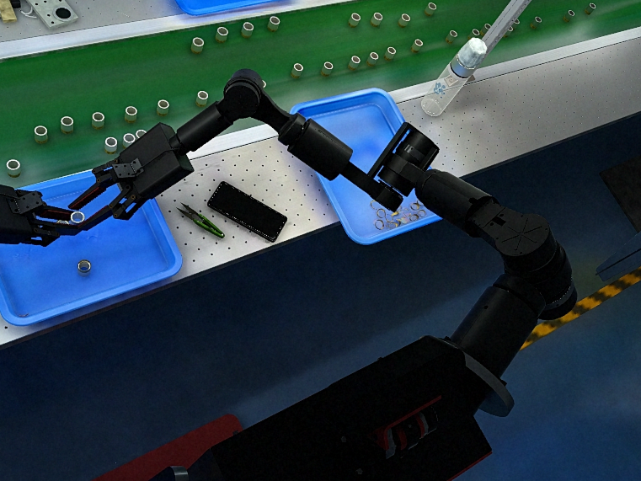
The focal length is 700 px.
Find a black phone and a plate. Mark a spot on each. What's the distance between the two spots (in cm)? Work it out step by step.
Black phone: at (245, 216), depth ≈ 150.1 cm
Plate: at (61, 16), depth ≈ 153.8 cm
Difference in the image plane ≈ 60.5 cm
Depth difference = 153.8 − 150.1 = 3.7 cm
Straight-line distance = √(difference in the image plane² + depth difference²) = √(60.5² + 3.7²) = 60.6 cm
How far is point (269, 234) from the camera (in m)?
1.505
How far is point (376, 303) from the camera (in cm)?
237.9
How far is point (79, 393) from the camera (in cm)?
190.6
